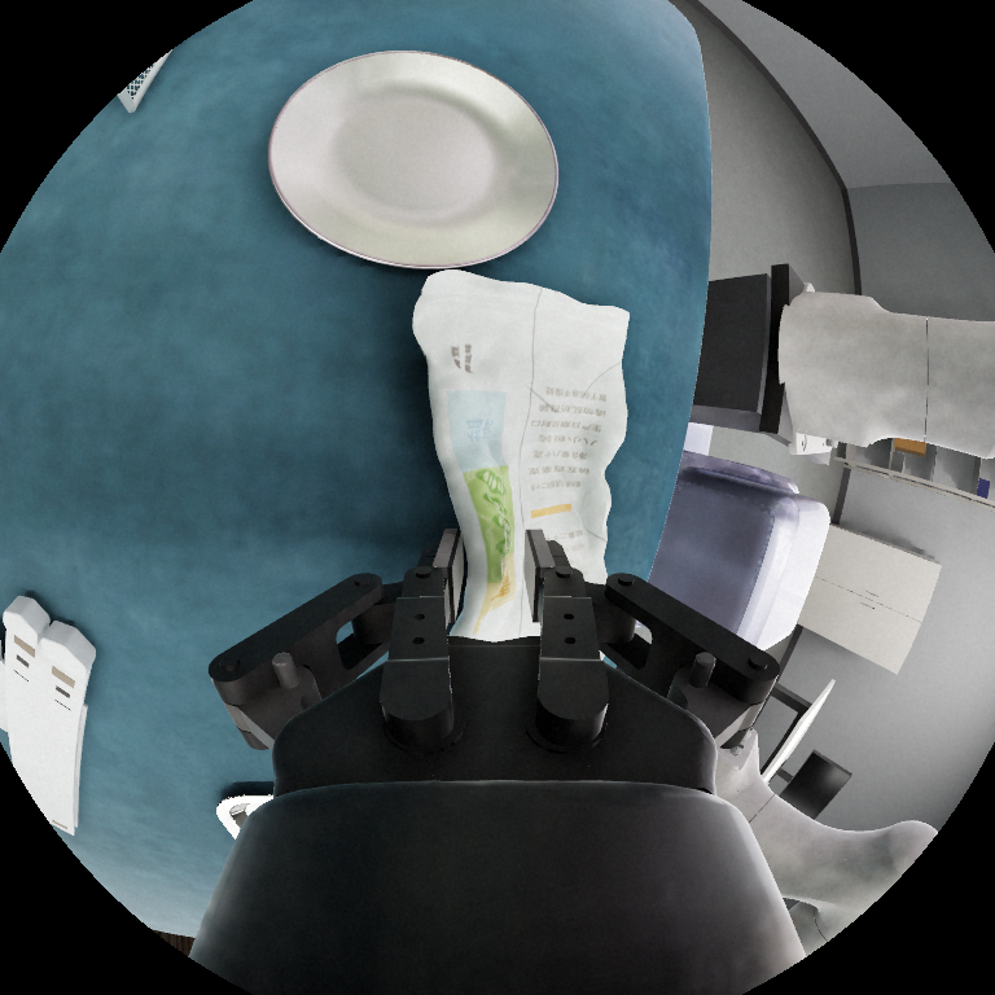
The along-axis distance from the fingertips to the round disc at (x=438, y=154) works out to 2.7 centimeters.
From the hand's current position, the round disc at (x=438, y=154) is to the left.
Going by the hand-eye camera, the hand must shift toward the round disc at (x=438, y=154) up.
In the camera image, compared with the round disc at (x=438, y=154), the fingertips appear lower.
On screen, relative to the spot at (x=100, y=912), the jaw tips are higher.
